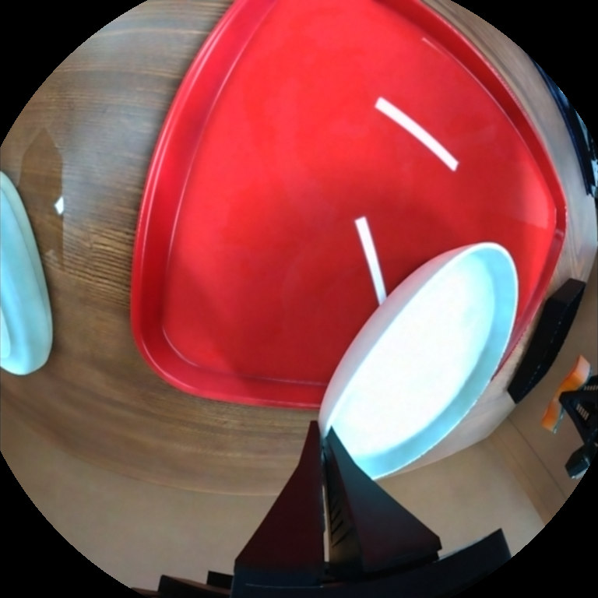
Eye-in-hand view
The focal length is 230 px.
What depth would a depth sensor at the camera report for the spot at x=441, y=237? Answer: 13.2 centimeters
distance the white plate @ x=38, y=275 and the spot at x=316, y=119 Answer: 19.5 centimeters
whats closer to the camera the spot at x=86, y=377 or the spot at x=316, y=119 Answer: the spot at x=316, y=119
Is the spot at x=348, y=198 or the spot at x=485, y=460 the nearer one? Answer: the spot at x=348, y=198
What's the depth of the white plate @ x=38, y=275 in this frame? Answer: 8.1 centimeters
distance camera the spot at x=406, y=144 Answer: 10.1 centimeters
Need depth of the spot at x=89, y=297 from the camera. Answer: 10.4 centimeters
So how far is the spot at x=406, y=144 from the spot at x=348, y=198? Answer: 5.1 centimeters
